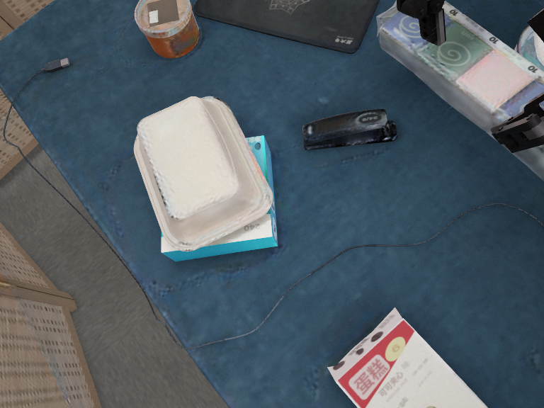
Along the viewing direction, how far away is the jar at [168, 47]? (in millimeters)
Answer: 705 mm.
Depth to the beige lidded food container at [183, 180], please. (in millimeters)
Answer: 522 mm.
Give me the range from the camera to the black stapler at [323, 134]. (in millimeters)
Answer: 612 mm.
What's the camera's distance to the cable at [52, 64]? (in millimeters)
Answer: 754 mm.
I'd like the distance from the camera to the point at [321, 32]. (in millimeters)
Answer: 702 mm.
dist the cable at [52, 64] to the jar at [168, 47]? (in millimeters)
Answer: 207 mm.
